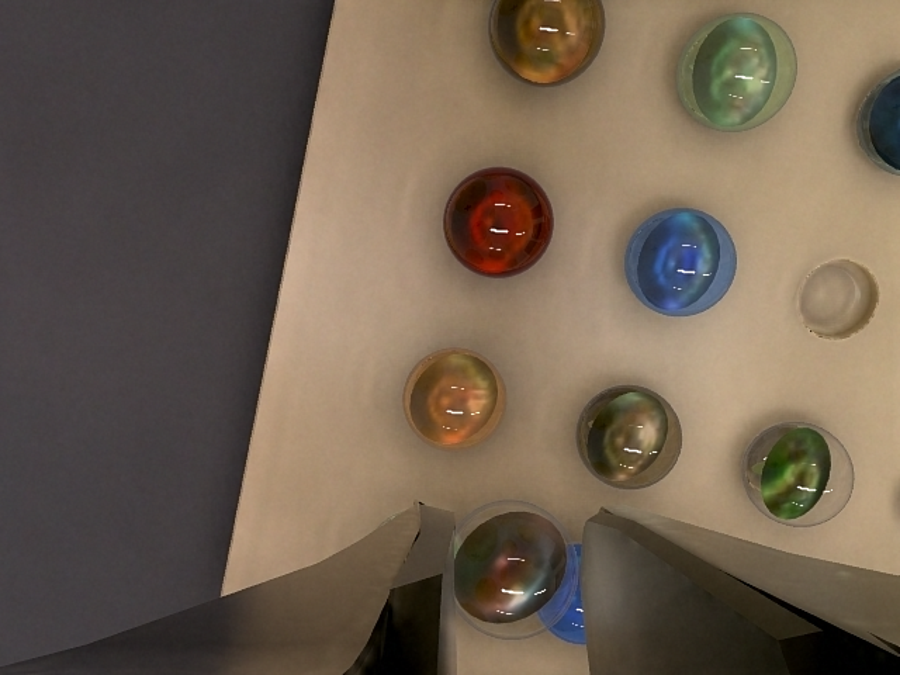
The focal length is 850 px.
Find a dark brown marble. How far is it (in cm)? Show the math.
Position in the image: (521, 551)
Edge pixels: (516, 500), (516, 639)
Apparent size = 639 − 500 = 139 px
True size ≈ 1.6 cm
Distance = focal length × true size / apparent size = 850 × 1.6 / 139 = 9.8 cm
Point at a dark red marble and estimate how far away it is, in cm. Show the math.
Position in the image: (511, 213)
Edge pixels: (498, 165), (498, 278)
Apparent size = 278 − 165 = 113 px
True size ≈ 1.4 cm
Distance = focal length × true size / apparent size = 850 × 1.4 / 113 = 10.5 cm
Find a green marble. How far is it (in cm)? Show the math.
Position in the image: (751, 52)
Edge pixels: (676, 72), (797, 72)
Apparent size = 797 − 676 = 121 px
True size ≈ 1.4 cm
Distance = focal length × true size / apparent size = 850 × 1.4 / 121 = 9.8 cm
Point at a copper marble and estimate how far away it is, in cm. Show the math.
Position in the image: (443, 414)
Edge pixels: (454, 347), (454, 452)
Apparent size = 452 − 347 = 105 px
True size ≈ 1.4 cm
Distance = focal length × true size / apparent size = 850 × 1.4 / 105 = 11.3 cm
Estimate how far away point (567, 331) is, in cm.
11.7
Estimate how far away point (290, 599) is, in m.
0.047
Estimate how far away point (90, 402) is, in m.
0.126
